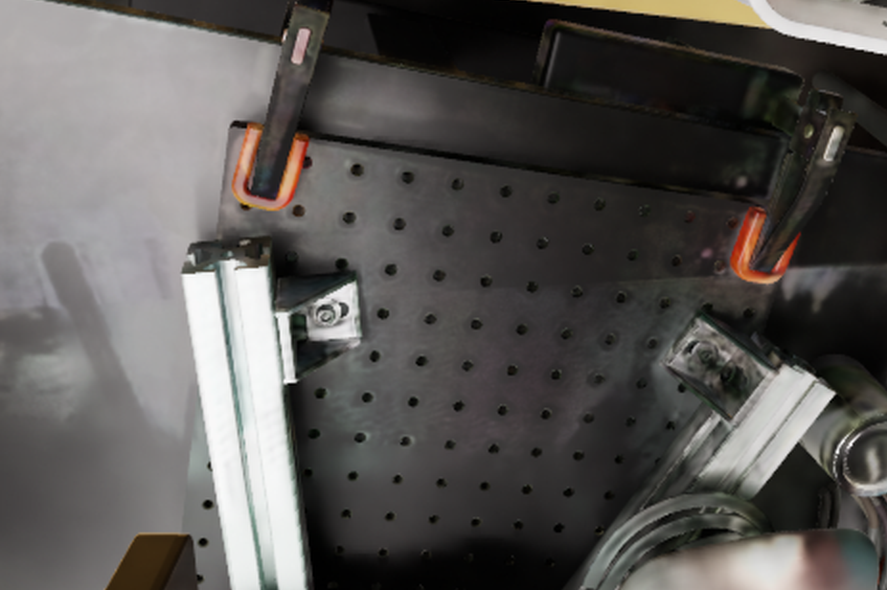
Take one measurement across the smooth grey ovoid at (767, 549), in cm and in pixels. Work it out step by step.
Real size ≈ 14.9 cm
Opposite edges: (602, 549), (877, 549)
Apparent size = 877 − 602 = 275 px
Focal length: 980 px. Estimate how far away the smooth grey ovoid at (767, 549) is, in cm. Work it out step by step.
Distance from the camera = focal length × real size / apparent size = 980 × 14.9 / 275 = 53.1 cm
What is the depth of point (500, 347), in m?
0.533
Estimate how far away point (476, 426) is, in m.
0.548
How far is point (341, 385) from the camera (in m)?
0.526
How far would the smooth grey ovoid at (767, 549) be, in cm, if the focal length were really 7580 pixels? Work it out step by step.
Distance from the camera = focal length × real size / apparent size = 7580 × 14.9 / 275 = 410.7 cm
